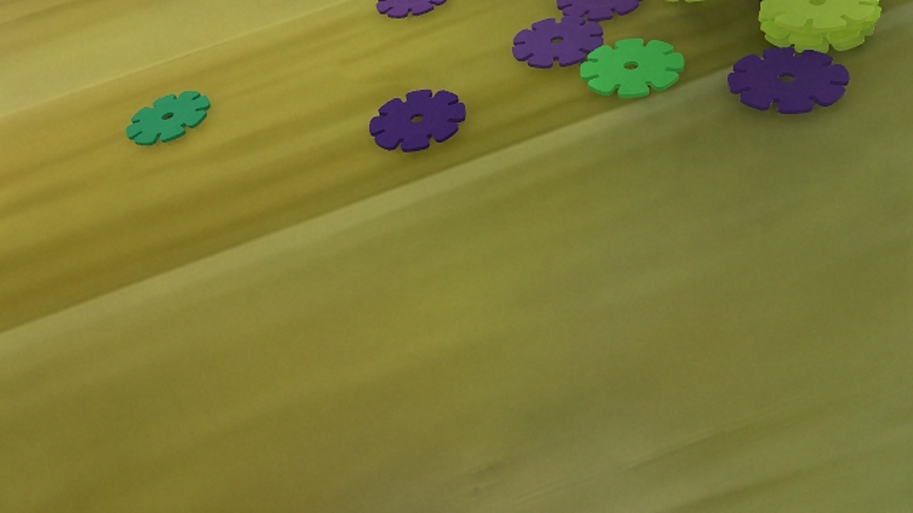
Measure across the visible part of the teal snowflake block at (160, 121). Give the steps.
Actual size ≈ 3.2 cm
Edge pixels: (128, 138), (208, 98)
Size in the image = √((208 − 128)² + (138 − 98)²) = 89 px
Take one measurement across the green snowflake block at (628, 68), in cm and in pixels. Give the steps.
Actual size ≈ 3.2 cm
Edge pixels: (580, 68), (683, 68)
Size in the image = 683 − 580 = 103 px
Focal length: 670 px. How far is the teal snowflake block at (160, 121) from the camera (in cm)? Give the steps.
Depth = focal length × actual size / size in the image = 670 × 3.2 / 89 = 24.1 cm
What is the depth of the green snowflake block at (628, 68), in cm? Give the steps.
Depth = focal length × actual size / size in the image = 670 × 3.2 / 103 = 20.8 cm
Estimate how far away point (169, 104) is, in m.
0.259
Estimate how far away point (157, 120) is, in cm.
25.2
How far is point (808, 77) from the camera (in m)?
0.195
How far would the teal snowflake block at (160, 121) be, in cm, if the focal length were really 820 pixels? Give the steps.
Depth = focal length × actual size / size in the image = 820 × 3.2 / 89 = 29.5 cm
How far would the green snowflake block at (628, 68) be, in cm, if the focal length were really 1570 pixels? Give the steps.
Depth = focal length × actual size / size in the image = 1570 × 3.2 / 103 = 48.8 cm
